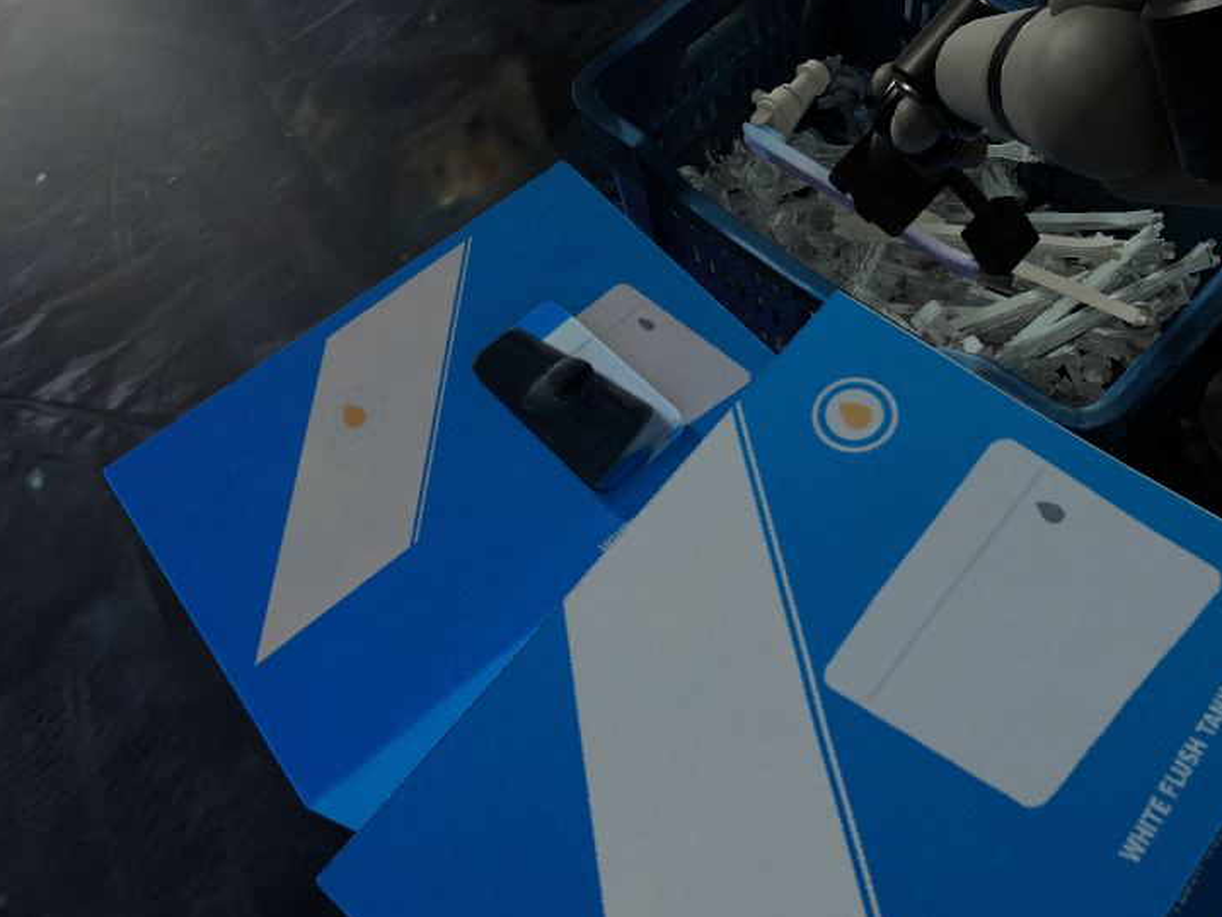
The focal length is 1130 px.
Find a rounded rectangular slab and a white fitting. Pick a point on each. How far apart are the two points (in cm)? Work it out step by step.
Rounded rectangular slab: at (578, 387), depth ≈ 87.2 cm
White fitting: at (774, 108), depth ≈ 94.2 cm
Offset in the image plane ≈ 28.4 cm
Depth offset = 94.2 − 87.2 = 7.0 cm
Straight-line distance = √(offset in the image plane² + depth offset²) = √(28.4² + 7.0²) = 29.2 cm
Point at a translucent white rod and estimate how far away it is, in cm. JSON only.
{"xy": [771, 145], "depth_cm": 93.3}
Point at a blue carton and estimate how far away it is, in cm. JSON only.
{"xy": [904, 682], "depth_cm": 62.4}
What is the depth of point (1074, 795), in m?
0.586
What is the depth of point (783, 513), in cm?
68.4
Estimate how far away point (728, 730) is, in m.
0.620
